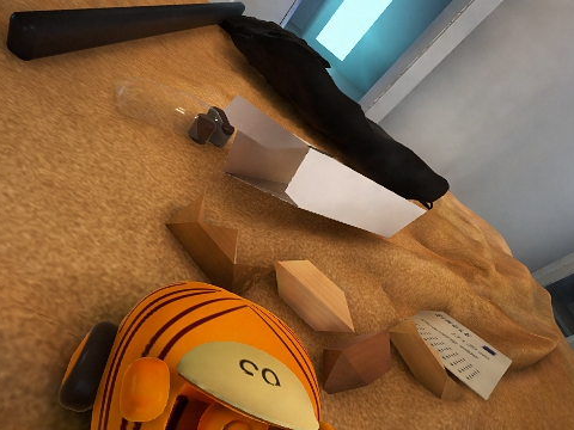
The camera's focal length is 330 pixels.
So how far away from us is the brown wooden block at 411,351 in this picture?
Around 24.8 cm
Say the depth of the white long box at 279,151.
Around 25.8 cm
distance from camera to the spot at pixel 287,102?
Around 46.4 cm
Camera-to-black bag at 327,109 range?
Around 39.7 cm
Is the spot at pixel 425,237 farther from the camera than the spot at pixel 107,257?
Yes
Would the black rod at 87,26 be farther from the viewpoint than the spot at pixel 118,350?
Yes
Find the depth of the spot at pixel 234,392.
Around 8.8 cm
